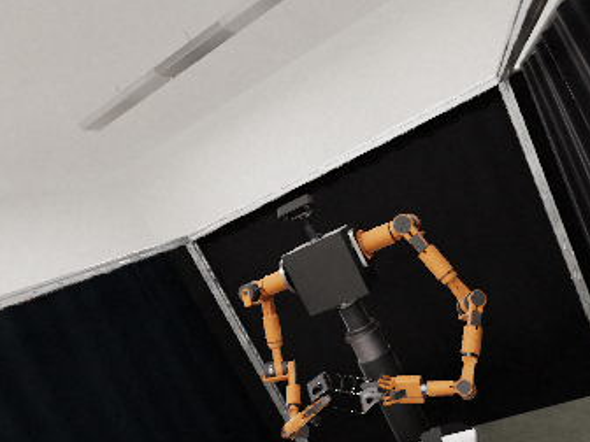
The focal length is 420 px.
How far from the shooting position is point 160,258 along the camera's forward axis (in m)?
2.931

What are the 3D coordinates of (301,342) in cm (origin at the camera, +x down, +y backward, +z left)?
(82.7, -274.9, -6.2)

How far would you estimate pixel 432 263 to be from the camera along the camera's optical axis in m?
1.423

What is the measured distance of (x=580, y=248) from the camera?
6.503ft

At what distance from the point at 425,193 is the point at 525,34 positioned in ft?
3.953

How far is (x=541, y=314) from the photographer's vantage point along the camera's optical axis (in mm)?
2098

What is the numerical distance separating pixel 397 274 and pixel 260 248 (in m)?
0.878

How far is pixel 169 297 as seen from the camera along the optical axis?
2833 mm

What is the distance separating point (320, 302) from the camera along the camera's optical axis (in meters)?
1.685

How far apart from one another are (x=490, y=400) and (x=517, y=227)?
1093 millimetres

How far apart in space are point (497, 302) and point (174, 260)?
81.81 inches

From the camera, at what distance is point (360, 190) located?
2.416 m

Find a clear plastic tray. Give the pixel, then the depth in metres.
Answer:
[348,390], 1.343 metres

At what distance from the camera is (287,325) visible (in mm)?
2765

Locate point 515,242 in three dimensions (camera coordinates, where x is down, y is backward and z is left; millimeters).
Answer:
(127, -2105, -1197)
